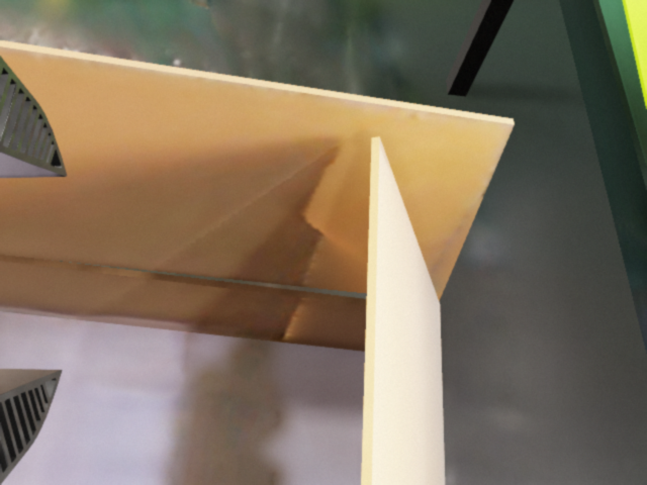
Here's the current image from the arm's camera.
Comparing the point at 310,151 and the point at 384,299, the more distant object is the point at 310,151.
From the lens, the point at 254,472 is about 0.480 metres away.
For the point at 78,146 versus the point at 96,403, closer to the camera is the point at 78,146.
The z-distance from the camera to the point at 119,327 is 0.516 metres.
